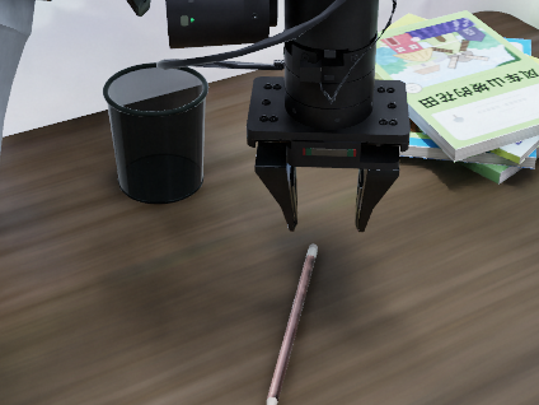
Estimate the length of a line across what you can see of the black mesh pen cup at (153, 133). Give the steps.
Real size ≈ 7.8 cm
Edges: (112, 133), (204, 133)
Size in the image = 204 - 112 = 92 px
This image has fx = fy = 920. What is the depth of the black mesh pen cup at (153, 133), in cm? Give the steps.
Depth = focal length · real size / size in the image = 920 · 7.8 / 92 = 78.0 cm
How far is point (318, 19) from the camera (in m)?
0.51
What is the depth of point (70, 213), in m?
0.79
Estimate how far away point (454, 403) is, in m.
0.62
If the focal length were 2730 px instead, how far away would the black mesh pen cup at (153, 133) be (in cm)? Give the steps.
Depth = focal length · real size / size in the image = 2730 · 7.8 / 92 = 231.5 cm
